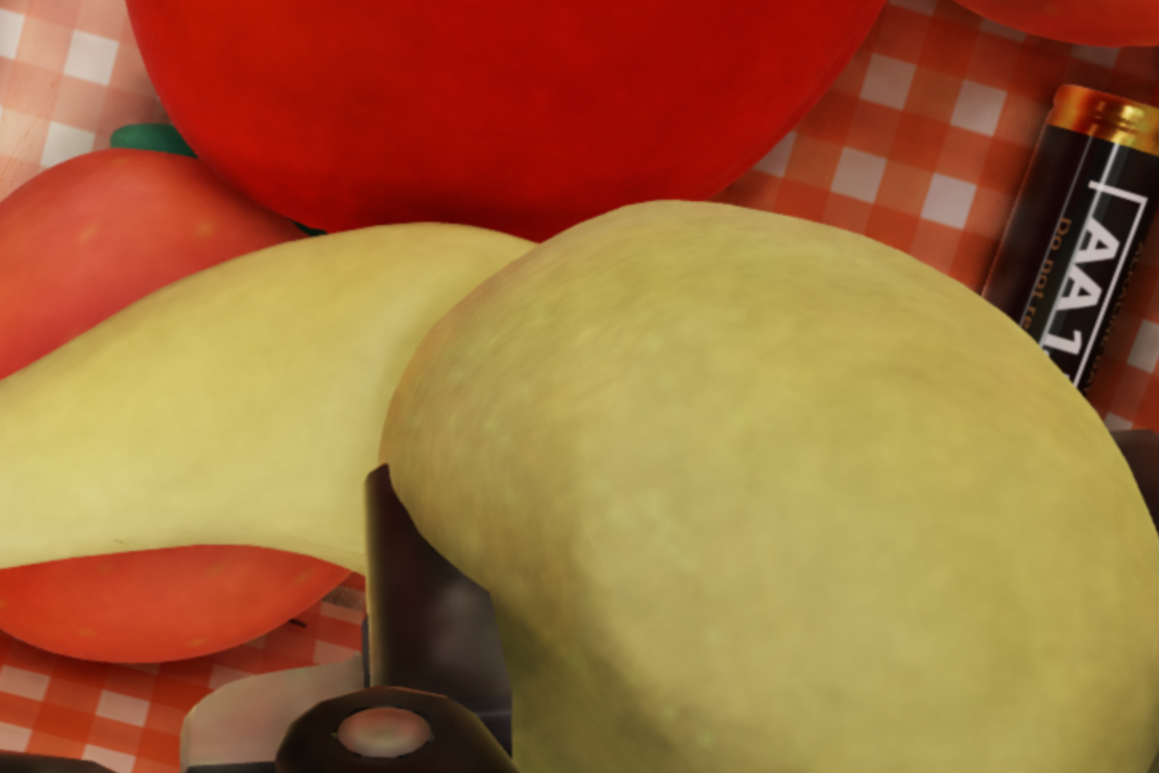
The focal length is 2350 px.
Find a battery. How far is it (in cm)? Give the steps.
Location: (1118, 142)
Edge pixels: (1012, 212), (1139, 260)
Size in the image = sqrt((1139 - 1012)^2 + (260 - 212)^2) = 136 px
Physical size ≈ 1.4 cm
Distance = focal length * physical size / size in the image = 2350 * 1.4 / 136 = 24.2 cm
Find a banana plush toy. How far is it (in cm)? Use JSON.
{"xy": [939, 730], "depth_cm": 12.6}
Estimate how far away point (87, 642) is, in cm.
23.2
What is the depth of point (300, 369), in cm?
19.7
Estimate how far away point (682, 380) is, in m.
0.136
